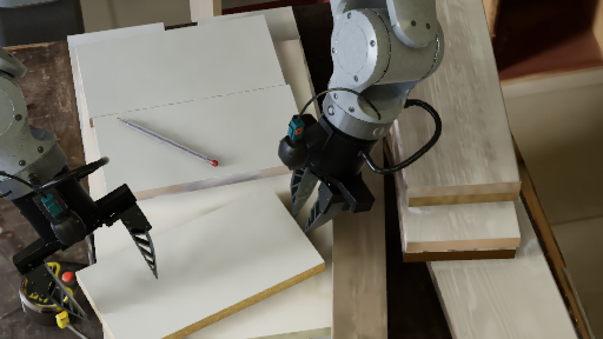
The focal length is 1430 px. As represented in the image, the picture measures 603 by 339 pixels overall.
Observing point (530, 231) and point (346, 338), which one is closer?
point (346, 338)

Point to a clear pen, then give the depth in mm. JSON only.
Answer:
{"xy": [163, 140], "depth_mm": 1674}

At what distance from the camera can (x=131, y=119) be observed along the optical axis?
1704 mm

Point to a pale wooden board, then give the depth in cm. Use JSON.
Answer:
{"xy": [476, 223], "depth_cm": 158.2}

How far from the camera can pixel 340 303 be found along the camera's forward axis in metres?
1.54

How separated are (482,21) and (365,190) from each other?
0.33 m

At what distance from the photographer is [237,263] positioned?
1569 millimetres

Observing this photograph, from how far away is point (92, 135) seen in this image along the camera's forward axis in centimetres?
171.1

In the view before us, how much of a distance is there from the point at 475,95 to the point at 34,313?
1.824 feet

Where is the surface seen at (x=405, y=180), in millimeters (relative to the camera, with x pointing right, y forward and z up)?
(115, 1575, -12)

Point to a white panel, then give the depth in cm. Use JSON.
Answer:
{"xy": [230, 51], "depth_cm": 177.7}

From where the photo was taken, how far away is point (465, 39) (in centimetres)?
171.2

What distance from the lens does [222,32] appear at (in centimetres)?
179.8

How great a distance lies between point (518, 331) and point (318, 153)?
0.29 m

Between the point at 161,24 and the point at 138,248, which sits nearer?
the point at 138,248

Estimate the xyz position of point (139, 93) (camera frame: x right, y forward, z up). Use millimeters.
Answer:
(-196, 1731, 92)

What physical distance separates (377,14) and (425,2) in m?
0.05

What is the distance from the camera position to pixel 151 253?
5.029 ft

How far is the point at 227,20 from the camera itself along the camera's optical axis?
181.1 centimetres

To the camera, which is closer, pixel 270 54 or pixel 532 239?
pixel 532 239
